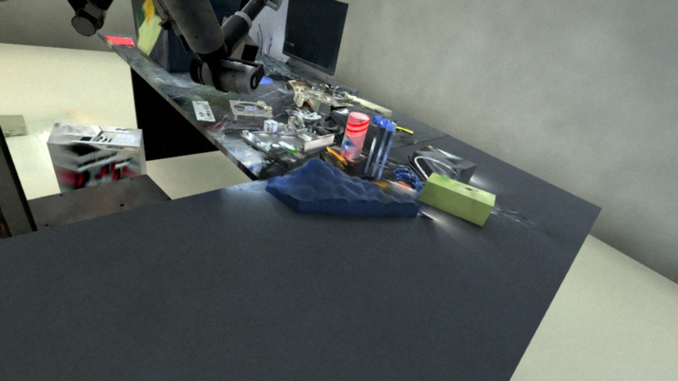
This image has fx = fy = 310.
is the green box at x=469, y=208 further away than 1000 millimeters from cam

Nope.

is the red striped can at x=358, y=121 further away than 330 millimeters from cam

Yep.

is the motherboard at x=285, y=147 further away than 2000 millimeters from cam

Nope.

